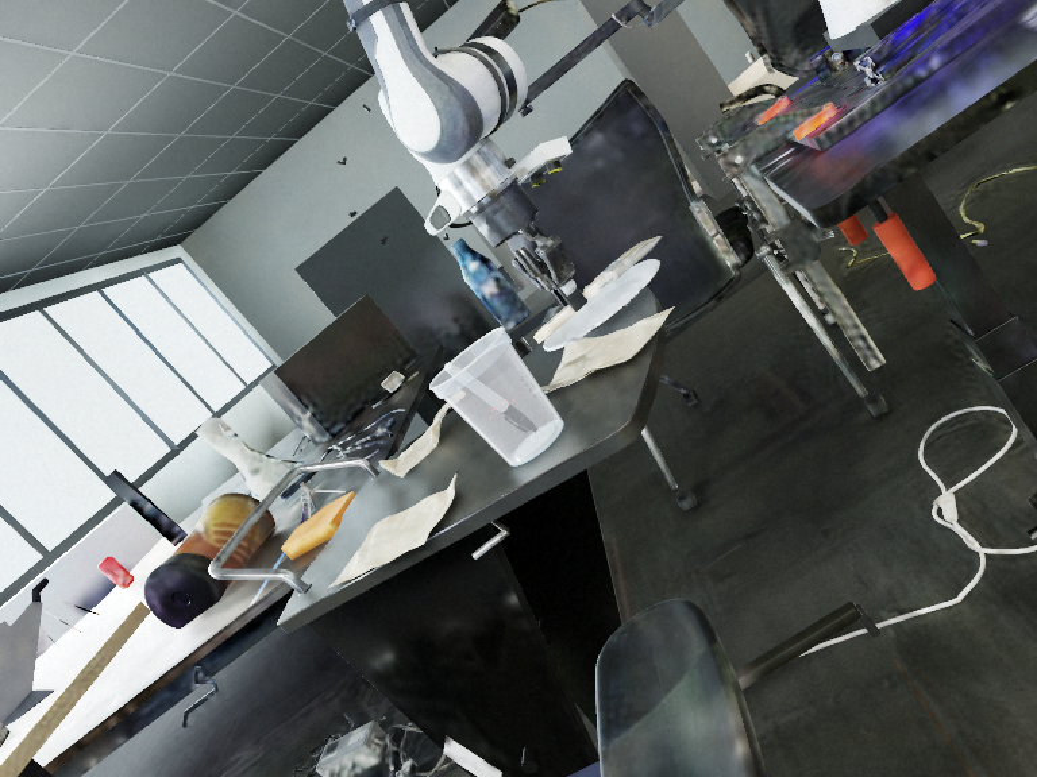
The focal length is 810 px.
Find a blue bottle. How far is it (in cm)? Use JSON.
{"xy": [502, 300], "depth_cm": 300.5}
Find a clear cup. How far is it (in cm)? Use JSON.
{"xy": [478, 395], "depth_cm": 75.0}
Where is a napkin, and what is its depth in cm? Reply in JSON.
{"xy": [384, 537], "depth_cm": 88.3}
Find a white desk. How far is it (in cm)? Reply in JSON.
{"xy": [26, 743], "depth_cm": 123.7}
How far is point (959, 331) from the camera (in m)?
0.87
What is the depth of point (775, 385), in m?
2.32
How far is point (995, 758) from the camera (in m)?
1.02
